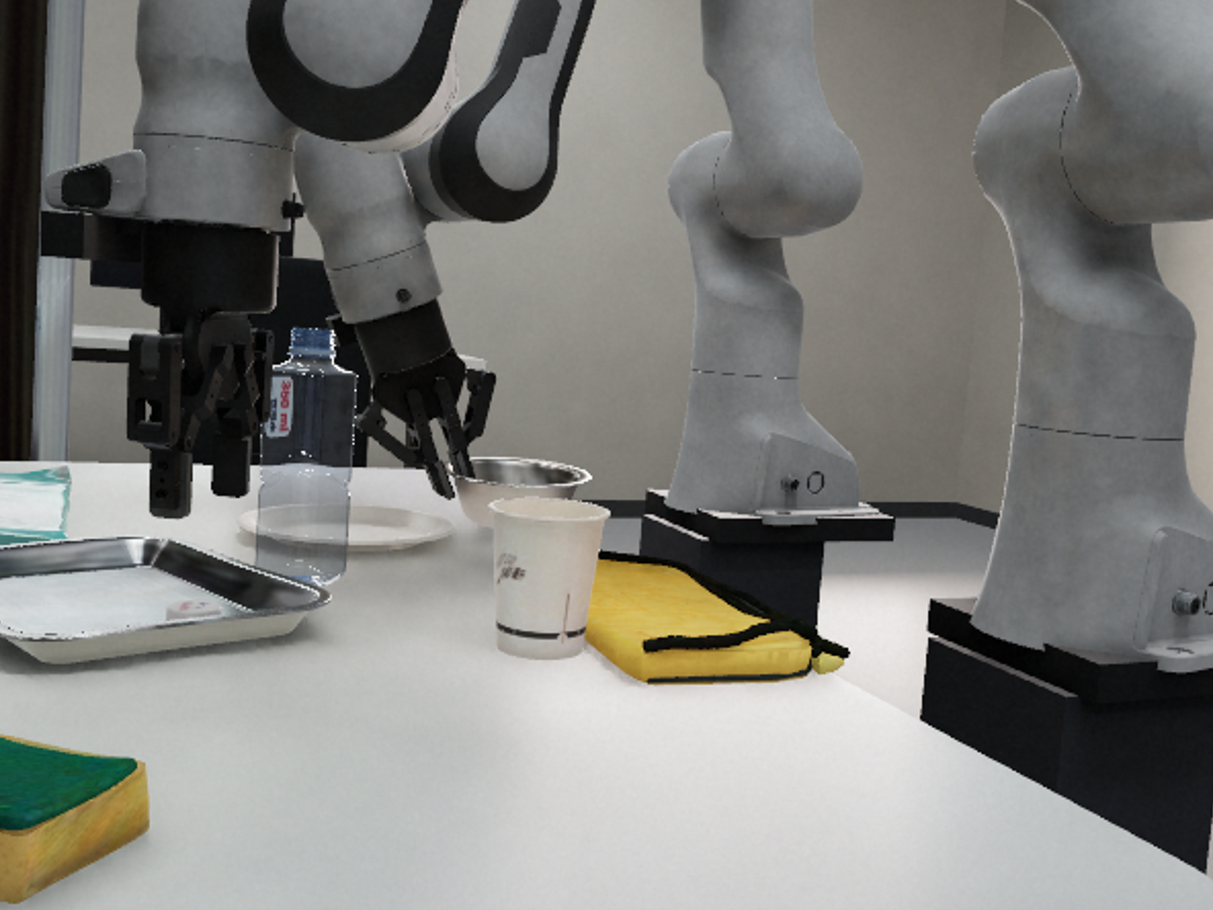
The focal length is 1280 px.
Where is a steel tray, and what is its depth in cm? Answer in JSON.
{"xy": [119, 603], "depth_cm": 81.6}
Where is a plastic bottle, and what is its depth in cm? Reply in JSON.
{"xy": [296, 540], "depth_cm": 87.6}
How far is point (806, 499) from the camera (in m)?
1.291
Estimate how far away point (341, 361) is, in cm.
252.4
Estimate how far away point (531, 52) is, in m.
1.023
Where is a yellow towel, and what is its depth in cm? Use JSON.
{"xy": [636, 595], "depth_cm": 89.9}
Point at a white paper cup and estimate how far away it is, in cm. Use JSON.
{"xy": [537, 597], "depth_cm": 76.1}
